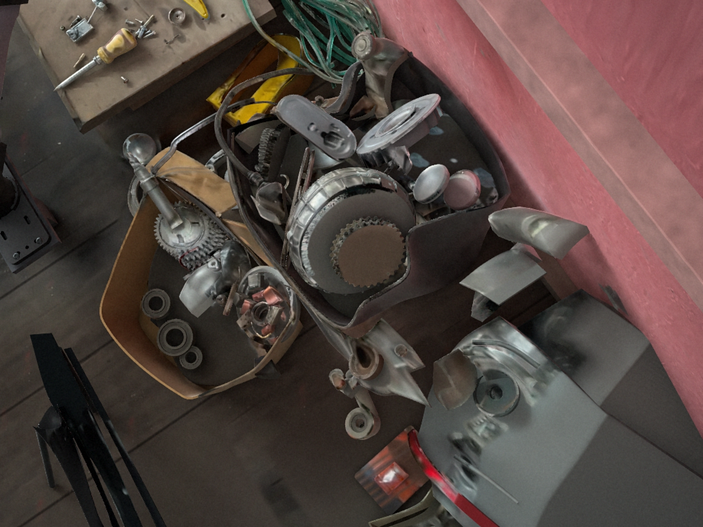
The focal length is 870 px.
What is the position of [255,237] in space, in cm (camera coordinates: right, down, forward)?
(-12.8, -3.5, 114.7)

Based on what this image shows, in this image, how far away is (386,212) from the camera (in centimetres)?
108.6

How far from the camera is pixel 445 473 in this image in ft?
3.903

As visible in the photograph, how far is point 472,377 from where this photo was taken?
114.6 centimetres

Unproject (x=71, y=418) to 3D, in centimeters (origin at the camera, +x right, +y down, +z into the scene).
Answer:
(-36.6, 20.2, 113.1)

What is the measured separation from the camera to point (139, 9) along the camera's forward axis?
1.344 metres

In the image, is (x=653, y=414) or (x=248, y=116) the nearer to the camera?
(x=653, y=414)

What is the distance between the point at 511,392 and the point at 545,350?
2.79 inches

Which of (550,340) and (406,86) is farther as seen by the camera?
(406,86)

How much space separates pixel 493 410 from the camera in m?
1.143

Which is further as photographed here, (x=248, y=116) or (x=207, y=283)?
(x=248, y=116)

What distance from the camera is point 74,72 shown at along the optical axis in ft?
4.375

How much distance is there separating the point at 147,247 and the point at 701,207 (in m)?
0.869

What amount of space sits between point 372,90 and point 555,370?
17.91 inches

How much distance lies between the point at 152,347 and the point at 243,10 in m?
0.534

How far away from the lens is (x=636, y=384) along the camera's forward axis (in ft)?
3.644

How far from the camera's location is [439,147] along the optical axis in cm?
120.7
